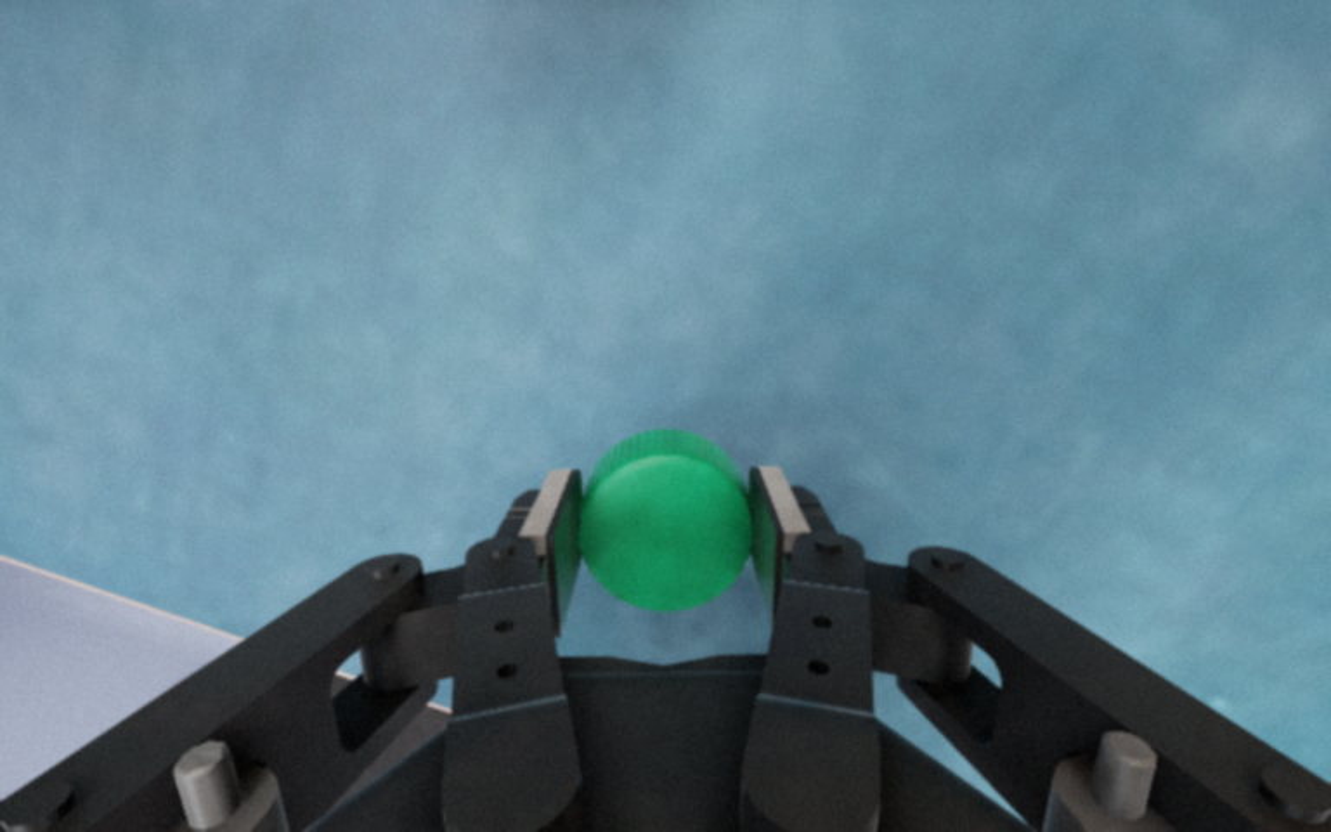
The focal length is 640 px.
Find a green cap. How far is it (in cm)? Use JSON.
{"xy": [635, 510], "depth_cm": 14.4}
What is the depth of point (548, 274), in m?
0.23
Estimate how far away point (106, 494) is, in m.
0.26
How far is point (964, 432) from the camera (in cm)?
24.8
